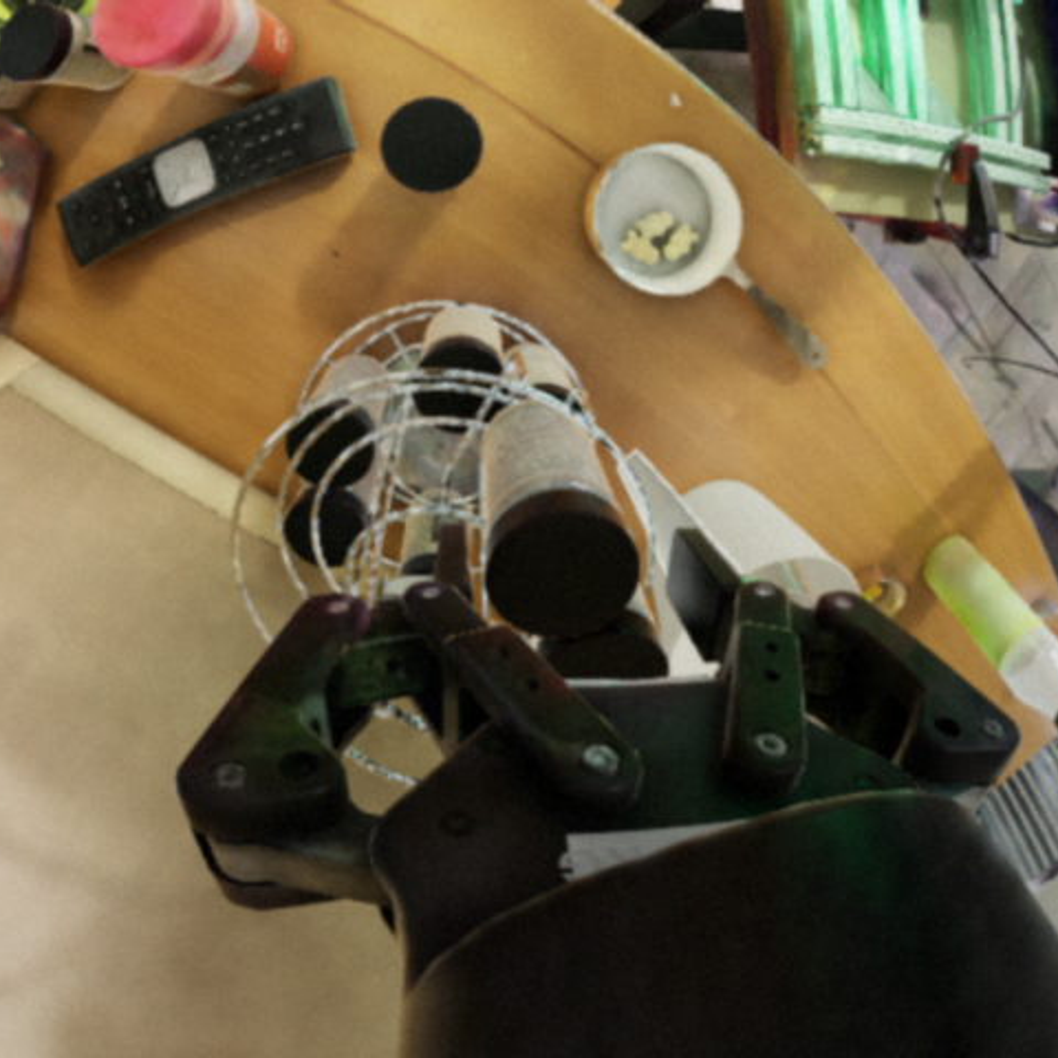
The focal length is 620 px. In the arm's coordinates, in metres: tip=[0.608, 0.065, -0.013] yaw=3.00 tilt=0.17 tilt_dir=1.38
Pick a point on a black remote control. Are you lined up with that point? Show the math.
Black remote control: at (239, 144)
Where the gripper would land: (562, 529)
Gap right in the image ≈ -0.156 m
Gap up in the image ≈ 0.128 m
Image right, in the arm's axes = (cos(yaw), sin(yaw)) = (cos(3.00), sin(3.00)) = (-0.990, 0.141)
Image up, in the arm's axes = (-sin(yaw), cos(yaw)) = (-0.141, -0.990)
Move = gap right × image right + gap up × image up = -0.156 × (-0.990, 0.141) + 0.128 × (-0.141, -0.990) = (0.136, -0.149) m
Goal = tip + move = (0.608, 0.065) + (0.136, -0.149) = (0.744, -0.084) m
Length of the move = √(0.136² + (-0.149)²) = 0.202 m
Lined up (within 0.02 m)? 0.202 ≥ 0.02, so no
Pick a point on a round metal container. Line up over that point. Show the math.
Round metal container: at (655, 179)
Where the gripper would land: (562, 529)
Gap right in the image ≈ 0.080 m
Gap up in the image ≈ 0.107 m
Image right, in the arm's axes = (cos(yaw), sin(yaw)) = (cos(3.00), sin(3.00)) = (-0.990, 0.141)
Image up, in the arm's axes = (-sin(yaw), cos(yaw)) = (-0.141, -0.990)
Move = gap right × image right + gap up × image up = 0.080 × (-0.990, 0.141) + 0.107 × (-0.141, -0.990) = (-0.094, -0.095) m
Goal = tip + move = (0.608, 0.065) + (-0.094, -0.095) = (0.514, -0.030) m
Length of the move = √((-0.094)² + (-0.095)²) = 0.134 m
Already lined up (within 0.02 m)? 0.134 ≥ 0.02, so no
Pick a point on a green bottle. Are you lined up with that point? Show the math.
Green bottle: at (1006, 613)
Where the gripper would land: (562, 529)
Gap right in the image ≈ 0.397 m
Gap up in the image ≈ -0.141 m
Image right, in the arm's axes = (cos(yaw), sin(yaw)) = (cos(3.00), sin(3.00)) = (-0.990, 0.141)
Image up, in the arm's axes = (-sin(yaw), cos(yaw)) = (-0.141, -0.990)
Move = gap right × image right + gap up × image up = 0.397 × (-0.990, 0.141) + (-0.141) × (-0.141, -0.990) = (-0.373, 0.196) m
Goal = tip + move = (0.608, 0.065) + (-0.373, 0.196) = (0.235, 0.261) m
Length of the move = √((-0.373)² + 0.196²) = 0.421 m
Lined up (within 0.02 m)? 0.421 ≥ 0.02, so no
